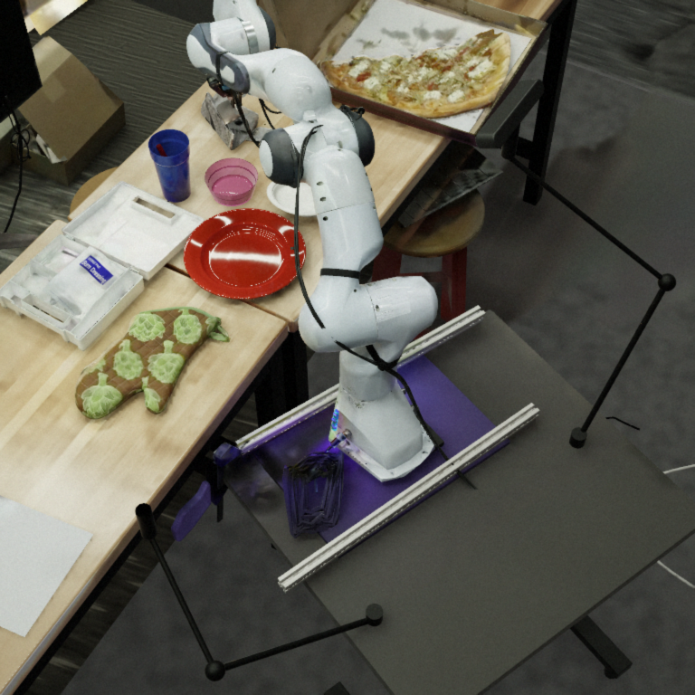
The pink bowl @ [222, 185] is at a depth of 262 centimetres.
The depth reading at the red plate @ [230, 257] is 248 centimetres.
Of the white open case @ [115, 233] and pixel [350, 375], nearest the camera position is pixel [350, 375].
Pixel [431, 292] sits 208 centimetres from the camera.
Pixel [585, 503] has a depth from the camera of 229 centimetres.
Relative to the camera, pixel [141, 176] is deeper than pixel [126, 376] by 38 centimetres.
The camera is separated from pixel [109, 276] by 241 centimetres.
